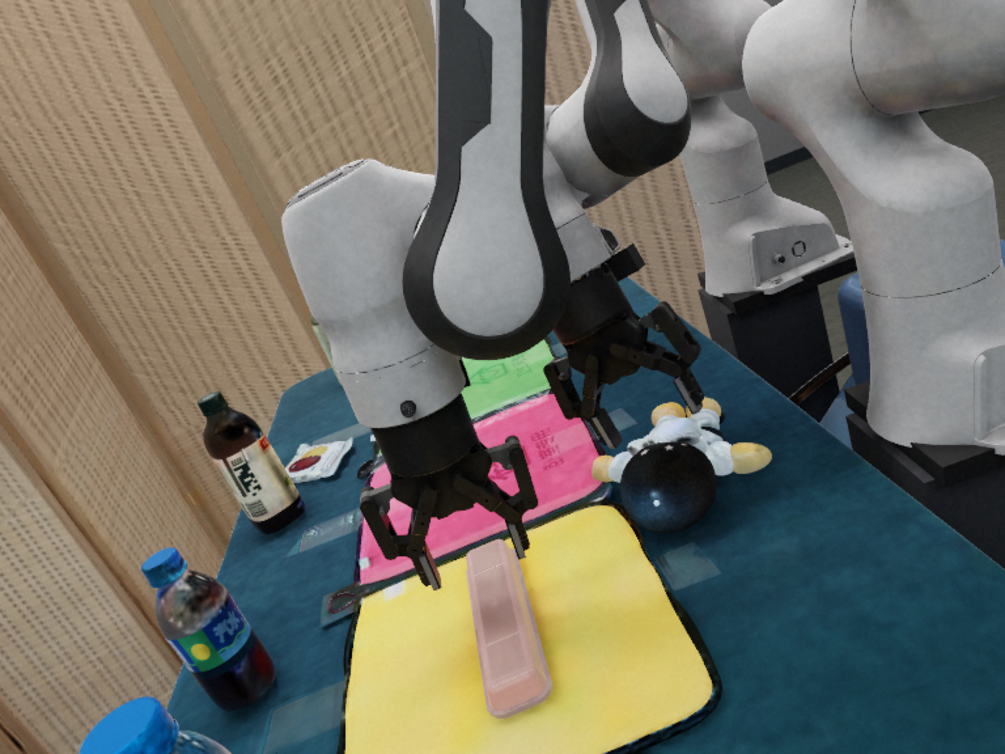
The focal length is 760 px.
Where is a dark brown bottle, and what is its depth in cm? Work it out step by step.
Location: (259, 474)
Endpoints: (217, 412), (285, 525)
Span in the image = sqrt((285 - 217)^2 + (525 - 412)^2) = 132 px
Real span: about 16.7 cm
Depth = focal length * real span / span in the image = 760 * 16.7 / 132 = 96.2 cm
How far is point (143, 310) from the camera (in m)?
1.809
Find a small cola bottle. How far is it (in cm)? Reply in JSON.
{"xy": [217, 668], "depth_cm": 65.7}
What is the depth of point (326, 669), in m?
0.697
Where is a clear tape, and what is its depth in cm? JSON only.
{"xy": [318, 710], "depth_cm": 65.2}
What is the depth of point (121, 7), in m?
1.573
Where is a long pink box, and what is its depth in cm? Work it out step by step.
Location: (503, 644)
Endpoints: (475, 635), (535, 620)
Span in the image = sqrt((535 - 475)^2 + (635 - 620)^2) = 62 px
Real span: about 5.2 cm
Depth = focal length * real span / span in the image = 760 * 5.2 / 62 = 63.7 cm
